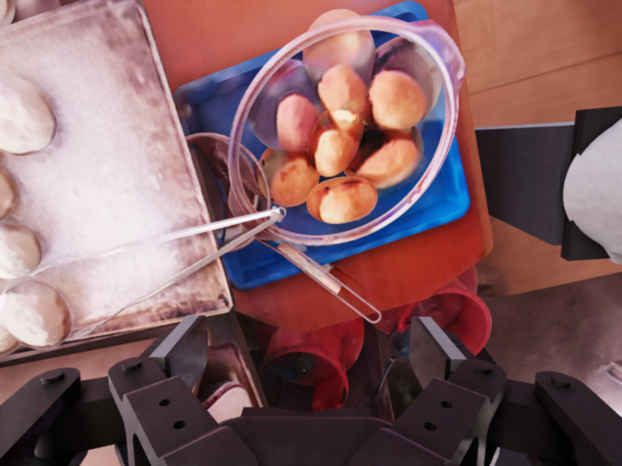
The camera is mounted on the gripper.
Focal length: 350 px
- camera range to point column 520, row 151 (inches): 19
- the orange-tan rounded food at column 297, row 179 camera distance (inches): 17
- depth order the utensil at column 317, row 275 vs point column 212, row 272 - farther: utensil at column 317, row 275
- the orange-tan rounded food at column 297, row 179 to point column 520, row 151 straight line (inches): 12
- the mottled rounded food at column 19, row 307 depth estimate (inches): 16
